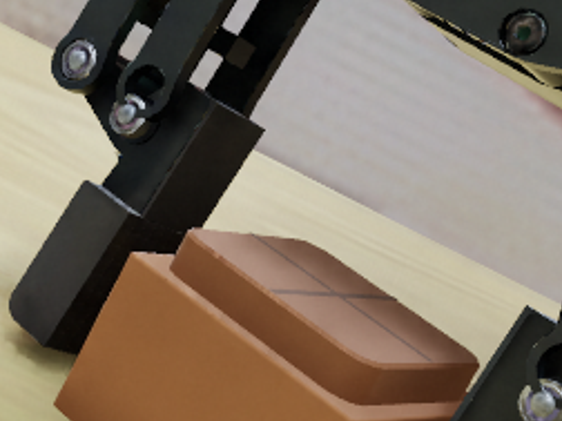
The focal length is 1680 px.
What is the Euclidean distance between the point at (244, 419) and the brown square brick near (212, 346), in centimeters? Answer in a sentence.
Answer: My estimate is 0.8cm.
What's the range from the camera to the brown square brick near (212, 346), in centimeters? Answer in a sentence.
Answer: Its depth is about 16.8cm.
the depth at the point at (536, 81), in centimeters? Tell me briefly.
Answer: 17.5cm.
